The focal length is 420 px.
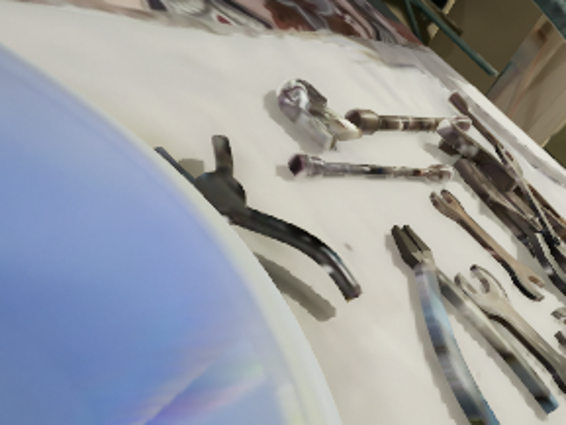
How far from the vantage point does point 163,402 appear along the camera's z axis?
136mm

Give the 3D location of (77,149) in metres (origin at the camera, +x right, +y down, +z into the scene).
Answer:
(-0.056, -0.015, 0.152)

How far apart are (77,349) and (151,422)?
38mm

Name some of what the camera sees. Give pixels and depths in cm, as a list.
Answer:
- thin metal socket rod [439, 175]: 39.5 cm

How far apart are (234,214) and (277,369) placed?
0.454ft

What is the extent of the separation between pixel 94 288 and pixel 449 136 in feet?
1.306

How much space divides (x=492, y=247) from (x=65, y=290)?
32.3 centimetres

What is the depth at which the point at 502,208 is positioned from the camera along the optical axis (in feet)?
1.315

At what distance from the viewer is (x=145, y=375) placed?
0.465 ft

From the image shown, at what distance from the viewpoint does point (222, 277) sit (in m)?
0.131

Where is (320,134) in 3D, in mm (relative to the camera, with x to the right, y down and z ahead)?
(37, -58, 355)

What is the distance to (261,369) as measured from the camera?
4.55 inches

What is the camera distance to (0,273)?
16.6 centimetres

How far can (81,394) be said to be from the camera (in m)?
0.156

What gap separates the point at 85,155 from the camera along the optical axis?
0.151m
